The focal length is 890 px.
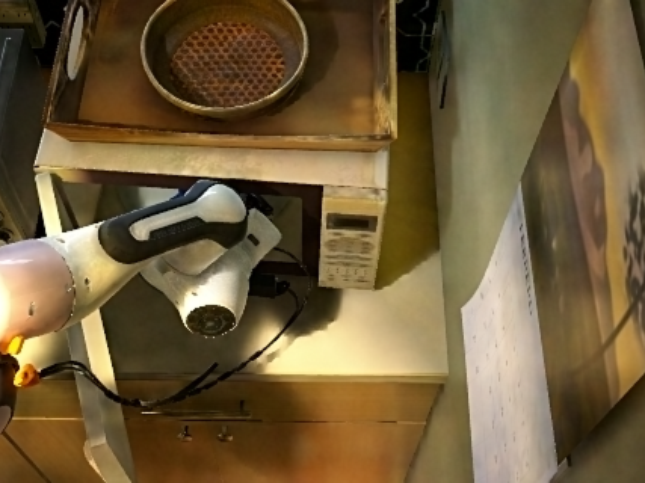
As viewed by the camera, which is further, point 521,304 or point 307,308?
point 307,308

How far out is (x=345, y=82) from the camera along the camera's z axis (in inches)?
53.87

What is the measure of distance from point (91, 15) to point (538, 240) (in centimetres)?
87.4

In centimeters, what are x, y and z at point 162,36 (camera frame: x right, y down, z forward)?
(-25.0, -31.9, 137.8)

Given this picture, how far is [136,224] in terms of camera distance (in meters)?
1.059

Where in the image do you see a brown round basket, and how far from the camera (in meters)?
(201, 68), 1.369 meters

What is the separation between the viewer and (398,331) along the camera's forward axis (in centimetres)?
150.2

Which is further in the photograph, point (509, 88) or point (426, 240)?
point (426, 240)

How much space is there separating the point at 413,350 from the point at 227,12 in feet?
2.072

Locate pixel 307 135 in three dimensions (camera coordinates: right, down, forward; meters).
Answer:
(-0.022, -0.158, 1.318)

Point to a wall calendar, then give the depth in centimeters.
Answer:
(574, 328), 73.1 centimeters

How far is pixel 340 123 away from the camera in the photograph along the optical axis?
52.36 inches

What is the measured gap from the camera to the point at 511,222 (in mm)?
959

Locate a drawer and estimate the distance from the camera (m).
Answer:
(387, 399), 1.570 m

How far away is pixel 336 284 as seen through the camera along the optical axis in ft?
4.913

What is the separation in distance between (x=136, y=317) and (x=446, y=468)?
1.898ft

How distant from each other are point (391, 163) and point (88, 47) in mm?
598

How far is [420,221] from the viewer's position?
1.611 metres

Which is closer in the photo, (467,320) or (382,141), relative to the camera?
(467,320)

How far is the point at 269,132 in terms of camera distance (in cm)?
132.0
